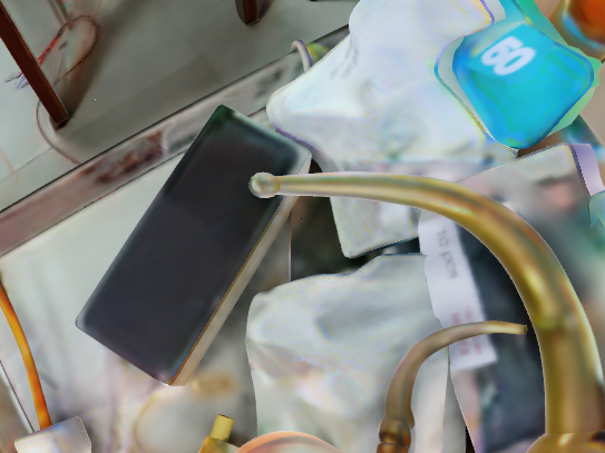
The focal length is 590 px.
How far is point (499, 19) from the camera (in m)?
0.27
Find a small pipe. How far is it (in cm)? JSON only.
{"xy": [402, 415], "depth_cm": 24.1}
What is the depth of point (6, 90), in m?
1.10
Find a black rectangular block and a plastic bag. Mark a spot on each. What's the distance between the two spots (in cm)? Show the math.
Black rectangular block: at (208, 258), depth ≈ 26.6 cm
Plastic bag: at (406, 89), depth ≈ 27.4 cm
Difference across the image ≈ 12.1 cm
Depth difference = 27.4 - 26.6 = 0.8 cm
Straight-line distance = sqrt(difference across the image^2 + depth difference^2) = sqrt(12.1^2 + 0.8^2) = 12.1 cm
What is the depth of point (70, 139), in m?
1.06
